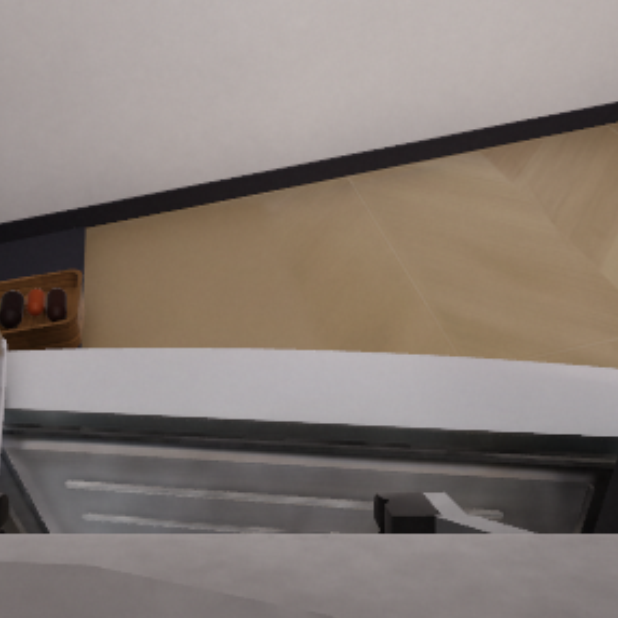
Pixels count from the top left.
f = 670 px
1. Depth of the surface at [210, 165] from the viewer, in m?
1.849
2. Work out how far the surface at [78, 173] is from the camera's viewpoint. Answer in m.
1.762
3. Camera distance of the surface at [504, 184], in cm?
188.5
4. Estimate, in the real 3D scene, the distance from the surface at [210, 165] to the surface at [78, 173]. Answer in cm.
36.4
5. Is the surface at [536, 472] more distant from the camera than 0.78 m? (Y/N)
N
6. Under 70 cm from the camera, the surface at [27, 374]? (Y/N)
Y
